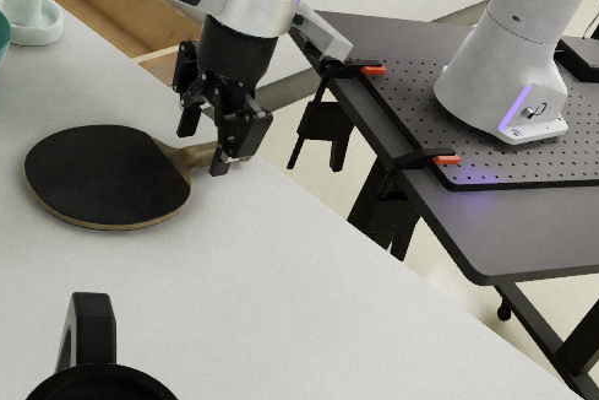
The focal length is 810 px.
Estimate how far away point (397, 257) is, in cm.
119.4
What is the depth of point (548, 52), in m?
1.109
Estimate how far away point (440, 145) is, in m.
1.114
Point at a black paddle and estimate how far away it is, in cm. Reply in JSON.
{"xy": [77, 193], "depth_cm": 78.1}
